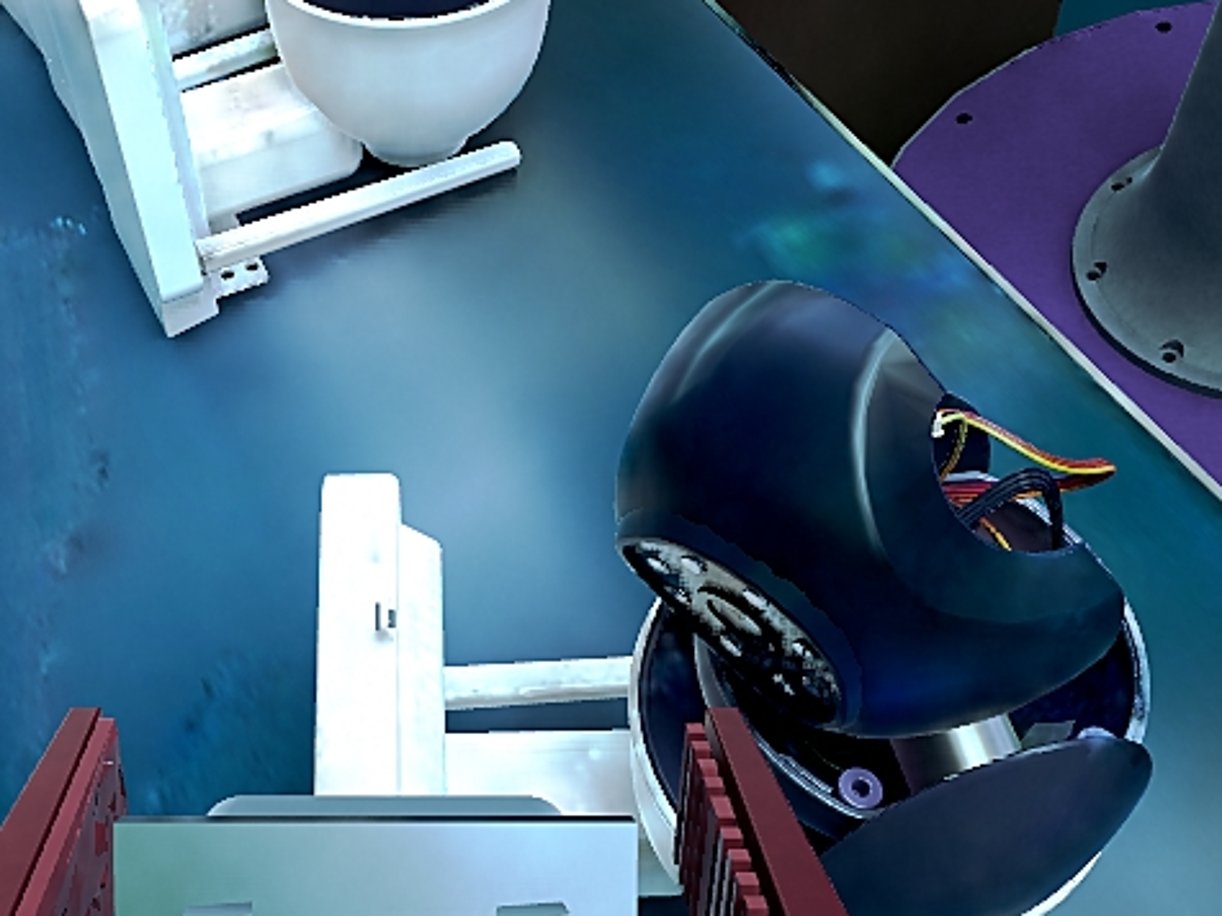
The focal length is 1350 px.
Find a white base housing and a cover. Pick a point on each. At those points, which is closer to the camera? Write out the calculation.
White base housing: pixel (392, 9), depth ≈ 48.6 cm
Cover: pixel (847, 531), depth ≈ 22.3 cm
Comparison: 22.3 < 48.6
Answer: cover
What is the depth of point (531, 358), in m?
0.53
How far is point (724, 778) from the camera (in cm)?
15.8
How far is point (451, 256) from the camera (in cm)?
56.8
